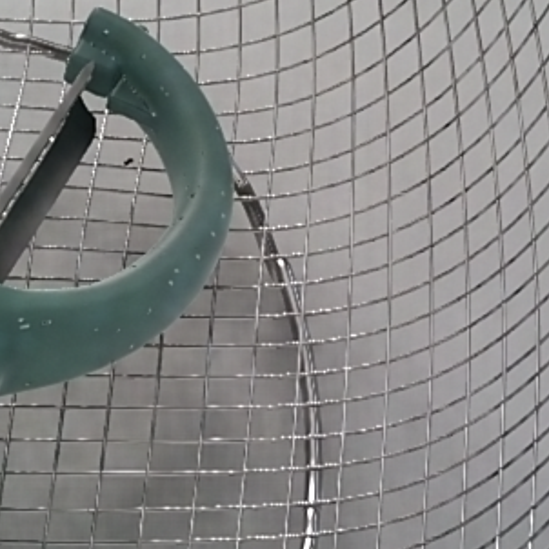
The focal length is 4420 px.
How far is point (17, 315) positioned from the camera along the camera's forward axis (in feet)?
1.87

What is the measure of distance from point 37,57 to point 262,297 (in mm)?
65

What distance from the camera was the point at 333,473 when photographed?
594 millimetres

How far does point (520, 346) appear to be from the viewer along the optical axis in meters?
0.62

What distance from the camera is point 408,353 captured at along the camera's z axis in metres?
0.58

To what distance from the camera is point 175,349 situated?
2.009ft

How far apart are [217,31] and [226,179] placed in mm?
73

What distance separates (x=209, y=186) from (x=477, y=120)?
0.227ft

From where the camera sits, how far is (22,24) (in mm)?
670

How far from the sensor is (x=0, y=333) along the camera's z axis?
22.40 inches

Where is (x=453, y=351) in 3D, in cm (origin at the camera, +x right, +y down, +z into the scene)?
(2.5, 1.1, 61.4)

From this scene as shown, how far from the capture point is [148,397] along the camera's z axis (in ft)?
1.98

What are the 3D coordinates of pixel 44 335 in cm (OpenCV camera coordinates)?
(-3.0, 0.8, 57.3)

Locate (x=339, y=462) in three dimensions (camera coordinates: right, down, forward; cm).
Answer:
(0.9, 2.5, 59.6)

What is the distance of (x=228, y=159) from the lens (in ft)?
1.99
